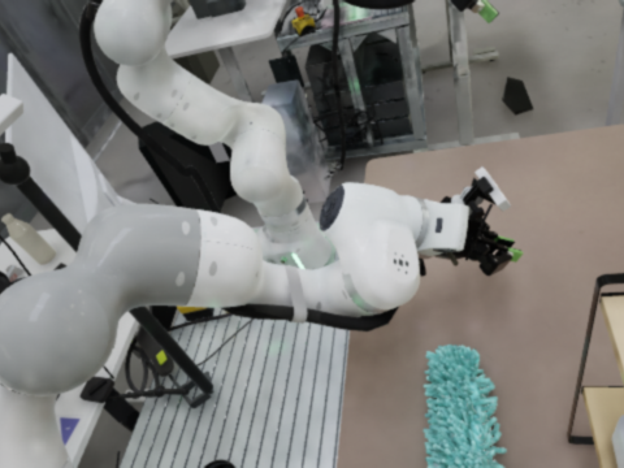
Q: Can you tell how far the teal duster seen at (463, 446) is from the camera in cm? No need to be exact. Just the number.
A: 65
Q: Guess how far the bottle seen at (27, 234) is from the lens. [cm] No need to be exact. Just the number.
A: 135
Q: What's the distance from my viewpoint to pixel (571, 337) in cm? No need to be exact. Just the number.
A: 77
Q: Could you estimate how far pixel (189, 189) is from the camera in cm? No need to be exact. Just the number.
A: 226
Q: Compare the depth of pixel (456, 349) and pixel (336, 38); which is closer to the camera?
A: pixel (456, 349)
Q: Estimate the camera's range to pixel (497, 180). [cm] No need to be exact. Just the number.
A: 106
Q: Along the viewing direction, how far away is pixel (554, 453) in cm? No need to be exact. Just the number.
A: 67
Q: From the camera, how far is pixel (248, 311) in cm? No need to be exact. Just the number.
A: 60
